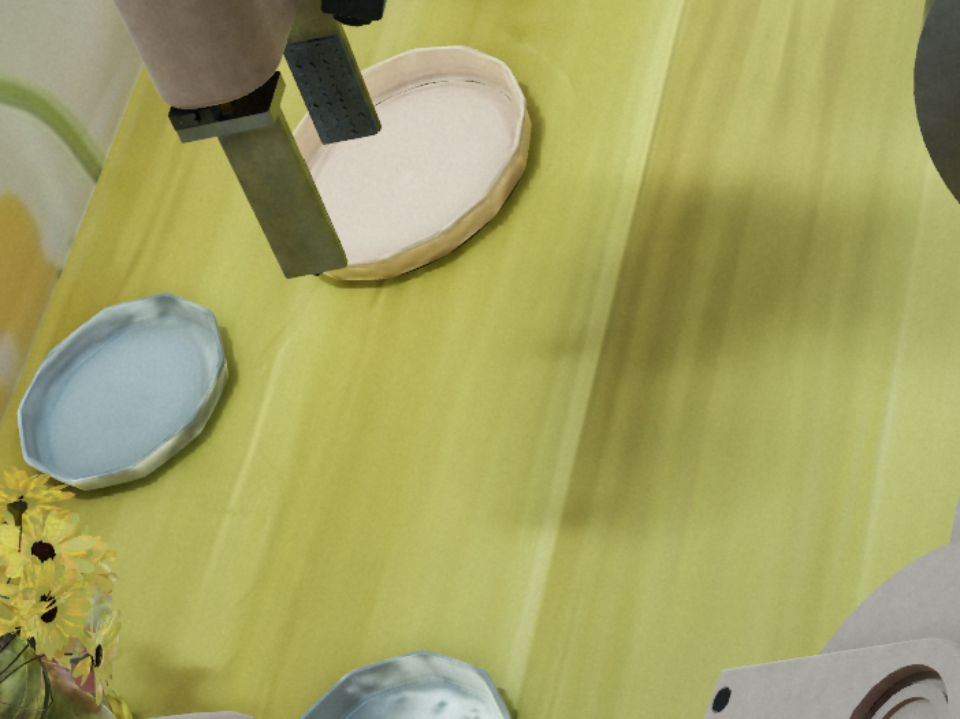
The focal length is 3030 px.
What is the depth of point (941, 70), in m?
0.685
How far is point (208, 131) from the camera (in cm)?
111.9
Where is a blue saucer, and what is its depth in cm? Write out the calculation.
Pixel: (90, 398)
Opposite edges: (31, 466), (215, 321)
Span in pixels = √((215 − 31)² + (466 − 321)²) = 234 px
True span ≈ 11.0 cm
Distance = focal length × true span ÷ span in pixels = 3030 × 11.0 ÷ 234 = 142.4 cm
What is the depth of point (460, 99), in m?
1.497
